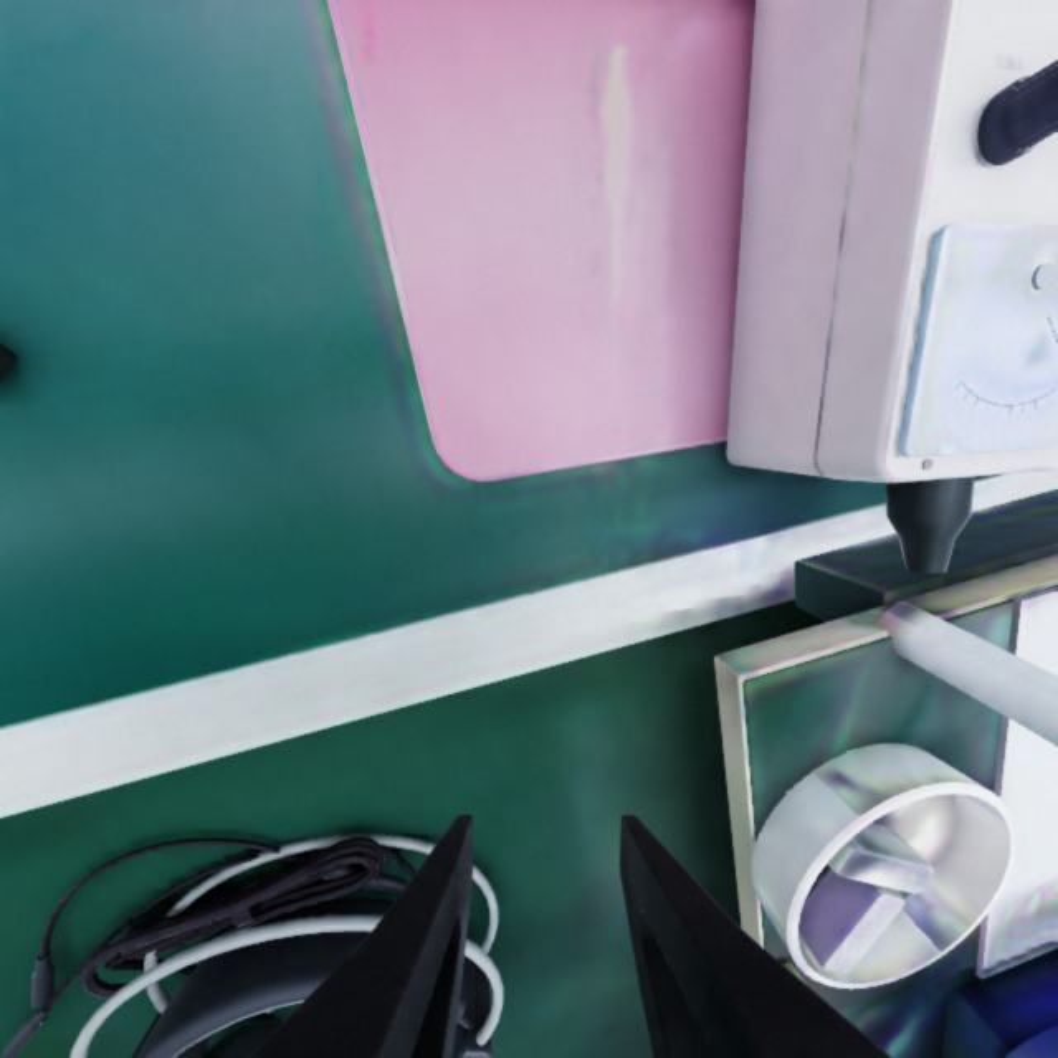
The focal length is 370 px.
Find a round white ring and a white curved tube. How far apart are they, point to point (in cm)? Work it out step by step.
Round white ring: pixel (888, 777), depth ≈ 12.7 cm
White curved tube: pixel (989, 678), depth ≈ 11.2 cm
Difference across the image ≈ 4.3 cm
Depth difference = 12.7 - 11.2 = 1.5 cm
Distance = √(difference across the image² + depth difference²) = √(4.3² + 1.5²) = 4.6 cm
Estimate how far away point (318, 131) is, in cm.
12.6
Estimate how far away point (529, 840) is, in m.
0.210
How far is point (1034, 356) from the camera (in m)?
0.100
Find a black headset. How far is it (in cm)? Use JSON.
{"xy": [275, 911], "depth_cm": 17.8}
